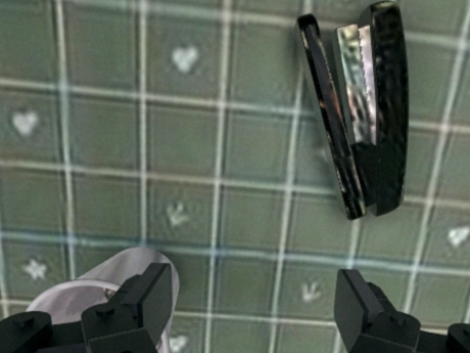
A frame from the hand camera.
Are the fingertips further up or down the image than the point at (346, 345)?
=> up
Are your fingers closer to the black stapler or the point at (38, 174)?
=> black stapler
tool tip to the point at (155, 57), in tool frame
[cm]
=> left by 6.0; up by 9.9; forward by 11.8
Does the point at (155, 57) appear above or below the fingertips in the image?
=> above
